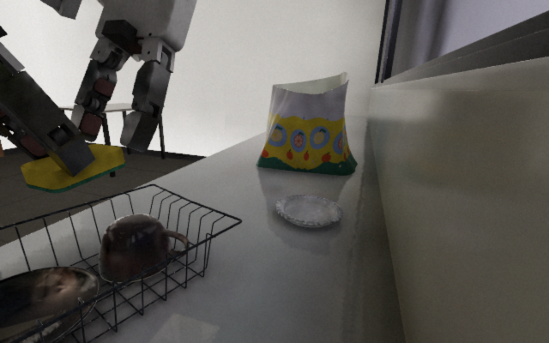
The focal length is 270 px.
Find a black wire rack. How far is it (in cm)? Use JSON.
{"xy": [20, 339], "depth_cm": 21.4}
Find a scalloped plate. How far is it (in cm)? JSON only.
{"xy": [304, 204], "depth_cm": 67.1}
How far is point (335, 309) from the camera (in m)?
0.364
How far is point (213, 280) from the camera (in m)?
0.410
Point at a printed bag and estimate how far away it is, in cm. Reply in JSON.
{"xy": [292, 129], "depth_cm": 85.6}
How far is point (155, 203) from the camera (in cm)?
66.2
